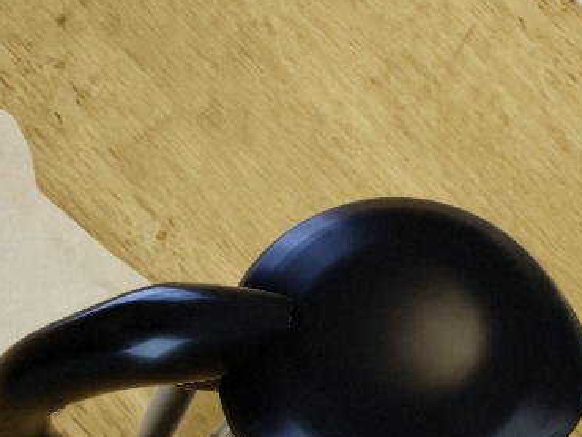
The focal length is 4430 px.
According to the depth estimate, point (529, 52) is 1.67 m from the camera.
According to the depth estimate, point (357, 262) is 1.38 m from the camera.
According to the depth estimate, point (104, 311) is 1.39 m from the camera.
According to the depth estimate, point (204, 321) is 1.37 m from the camera.
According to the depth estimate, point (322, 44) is 1.67 m from the camera.
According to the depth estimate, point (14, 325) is 1.61 m from the camera.
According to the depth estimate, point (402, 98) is 1.66 m from the camera.
